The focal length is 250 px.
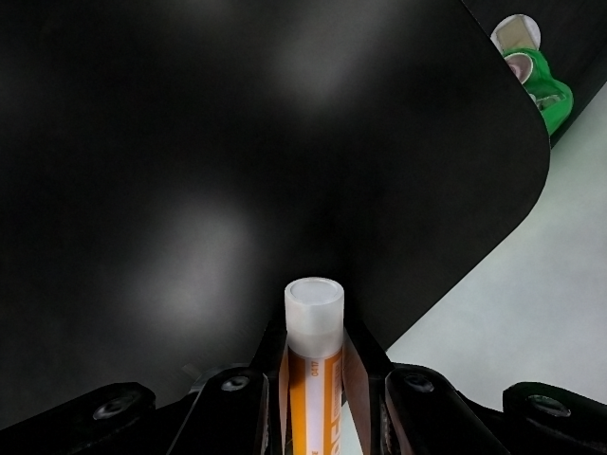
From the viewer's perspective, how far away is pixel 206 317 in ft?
0.298

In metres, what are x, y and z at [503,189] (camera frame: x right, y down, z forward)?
(0.066, -0.013, 0.083)

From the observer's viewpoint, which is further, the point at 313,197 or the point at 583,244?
the point at 583,244

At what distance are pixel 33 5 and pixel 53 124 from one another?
0.103 feet

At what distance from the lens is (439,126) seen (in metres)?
0.078

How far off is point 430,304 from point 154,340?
10.2 cm

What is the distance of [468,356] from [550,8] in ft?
4.211

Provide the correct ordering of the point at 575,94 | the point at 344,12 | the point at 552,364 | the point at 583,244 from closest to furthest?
the point at 344,12 → the point at 552,364 → the point at 583,244 → the point at 575,94

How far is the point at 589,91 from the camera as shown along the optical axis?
2.948ft

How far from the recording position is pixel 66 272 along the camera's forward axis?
3.41 inches

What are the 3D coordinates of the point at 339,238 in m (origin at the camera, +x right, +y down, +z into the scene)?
(0.012, 0.004, 0.085)

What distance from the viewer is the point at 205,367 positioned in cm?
9.5

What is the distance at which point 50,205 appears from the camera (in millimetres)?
82

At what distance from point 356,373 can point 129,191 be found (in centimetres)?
8.7

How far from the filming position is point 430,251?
87 millimetres

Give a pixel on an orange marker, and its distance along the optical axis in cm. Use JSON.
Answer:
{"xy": [320, 370], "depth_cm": 7.3}

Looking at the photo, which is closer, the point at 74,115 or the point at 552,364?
the point at 74,115

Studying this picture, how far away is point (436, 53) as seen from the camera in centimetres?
7.4
